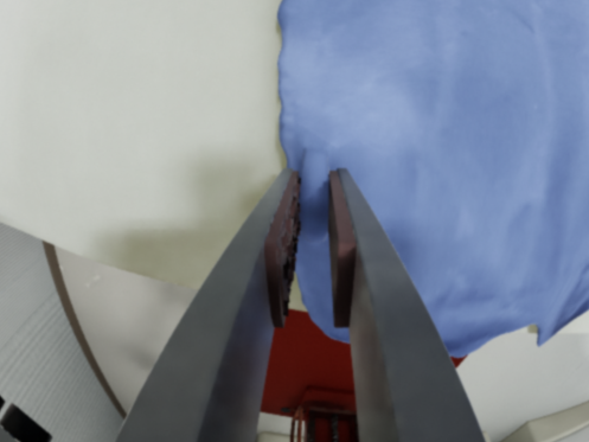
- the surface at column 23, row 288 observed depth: 65.6 centimetres
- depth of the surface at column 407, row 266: 11.6 centimetres
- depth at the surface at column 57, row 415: 73.0 centimetres
